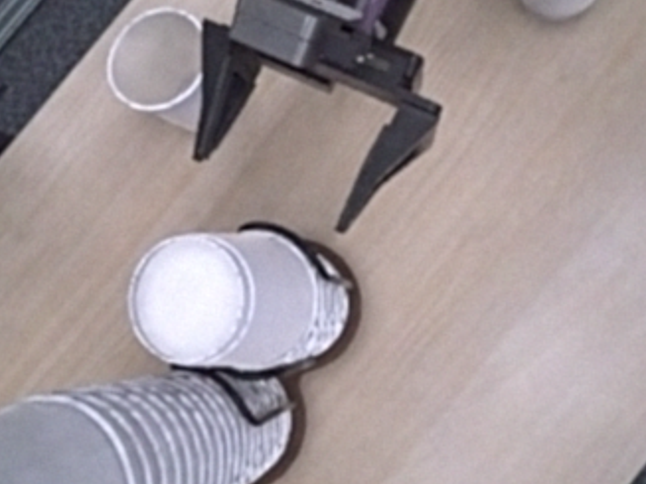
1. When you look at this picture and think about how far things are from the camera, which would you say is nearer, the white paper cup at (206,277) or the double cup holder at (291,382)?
The white paper cup
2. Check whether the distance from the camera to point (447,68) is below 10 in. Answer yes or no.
No
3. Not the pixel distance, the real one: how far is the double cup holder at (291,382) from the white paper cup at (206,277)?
9.2 in
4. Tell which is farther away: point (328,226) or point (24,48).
Point (24,48)
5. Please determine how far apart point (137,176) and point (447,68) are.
12.1 in
